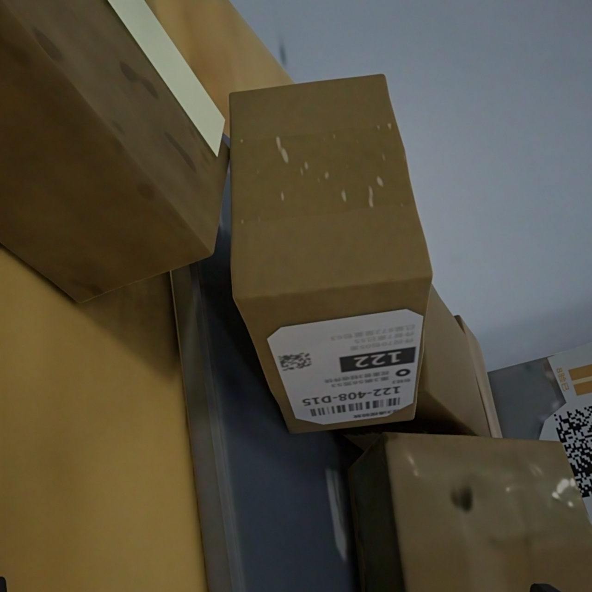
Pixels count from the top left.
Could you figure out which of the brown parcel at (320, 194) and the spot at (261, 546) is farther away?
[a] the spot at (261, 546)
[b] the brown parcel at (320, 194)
[a] the spot at (261, 546)
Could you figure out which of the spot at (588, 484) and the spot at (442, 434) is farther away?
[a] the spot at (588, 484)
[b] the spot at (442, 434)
[a] the spot at (588, 484)
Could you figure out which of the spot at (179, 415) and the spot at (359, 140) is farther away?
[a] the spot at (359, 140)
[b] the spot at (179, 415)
[b] the spot at (179, 415)
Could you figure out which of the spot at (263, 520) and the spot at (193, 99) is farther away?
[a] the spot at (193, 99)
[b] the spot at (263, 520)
[b] the spot at (263, 520)
